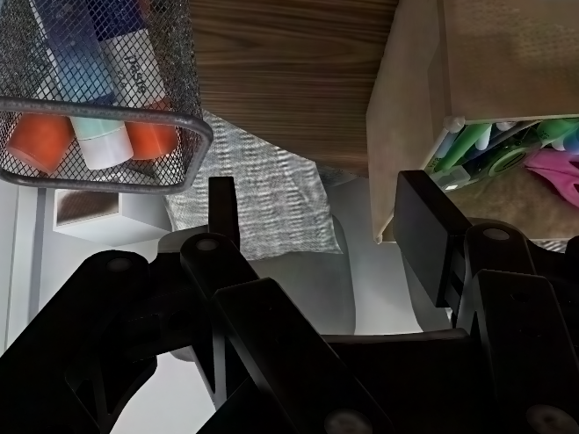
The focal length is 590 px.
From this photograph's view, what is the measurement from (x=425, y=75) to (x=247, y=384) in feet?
0.712

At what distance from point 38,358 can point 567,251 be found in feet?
0.347

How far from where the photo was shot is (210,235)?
0.417 ft

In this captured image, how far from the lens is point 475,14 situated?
0.832 feet

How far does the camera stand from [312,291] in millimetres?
1552

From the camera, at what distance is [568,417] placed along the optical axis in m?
0.081

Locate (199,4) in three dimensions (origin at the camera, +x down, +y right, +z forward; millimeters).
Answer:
(-121, -52, 326)

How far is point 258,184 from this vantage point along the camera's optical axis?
1364mm

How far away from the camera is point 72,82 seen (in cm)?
24.9

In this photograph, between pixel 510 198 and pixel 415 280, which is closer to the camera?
pixel 510 198

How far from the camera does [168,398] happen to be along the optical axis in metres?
1.936

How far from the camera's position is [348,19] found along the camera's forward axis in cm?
35.0

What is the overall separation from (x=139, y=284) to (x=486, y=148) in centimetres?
33.2

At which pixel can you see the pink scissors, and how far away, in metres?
(549, 165), 0.456 metres

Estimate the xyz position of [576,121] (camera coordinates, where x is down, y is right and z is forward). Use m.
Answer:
(-0.057, 0.166, 0.369)

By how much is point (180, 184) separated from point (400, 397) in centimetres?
22.3

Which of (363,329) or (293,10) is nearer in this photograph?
(293,10)
